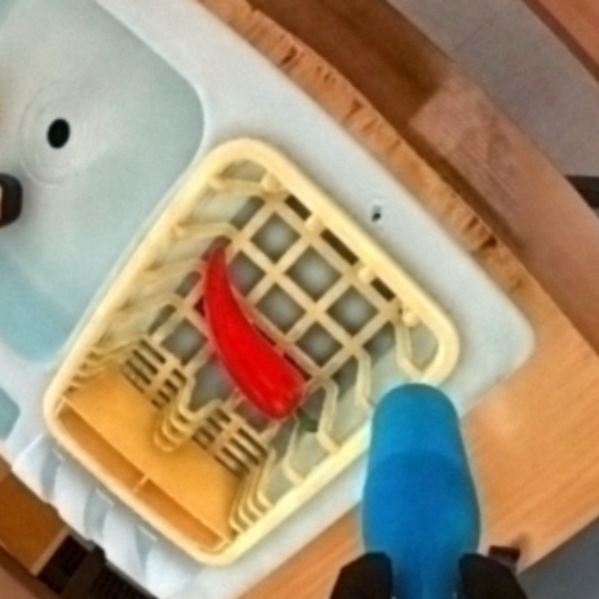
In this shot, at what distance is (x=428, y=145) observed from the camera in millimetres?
283

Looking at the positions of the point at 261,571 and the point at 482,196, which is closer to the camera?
the point at 261,571

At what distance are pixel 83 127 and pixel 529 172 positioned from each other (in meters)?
0.257

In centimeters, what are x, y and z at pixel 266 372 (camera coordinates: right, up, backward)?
(-1.6, -3.5, -25.1)

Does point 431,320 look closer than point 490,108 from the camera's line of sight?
Yes

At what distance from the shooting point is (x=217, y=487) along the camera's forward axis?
270 millimetres

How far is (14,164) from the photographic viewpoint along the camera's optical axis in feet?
0.966

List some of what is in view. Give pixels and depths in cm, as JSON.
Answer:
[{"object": "red chili pepper", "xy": [224, 318], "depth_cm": 25.7}, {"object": "yellow dish rack", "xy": [167, 477], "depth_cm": 25.4}]

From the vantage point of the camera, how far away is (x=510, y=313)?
0.204m

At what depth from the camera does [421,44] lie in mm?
271

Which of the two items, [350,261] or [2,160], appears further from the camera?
[2,160]

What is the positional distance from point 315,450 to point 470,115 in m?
0.201

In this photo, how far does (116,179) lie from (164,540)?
0.659 feet

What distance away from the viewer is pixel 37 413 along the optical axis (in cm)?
26.2

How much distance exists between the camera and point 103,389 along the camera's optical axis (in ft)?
0.873

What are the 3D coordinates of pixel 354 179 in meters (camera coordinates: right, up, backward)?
(0.020, 0.048, -0.204)

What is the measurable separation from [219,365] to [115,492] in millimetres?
90

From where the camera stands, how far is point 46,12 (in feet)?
0.882
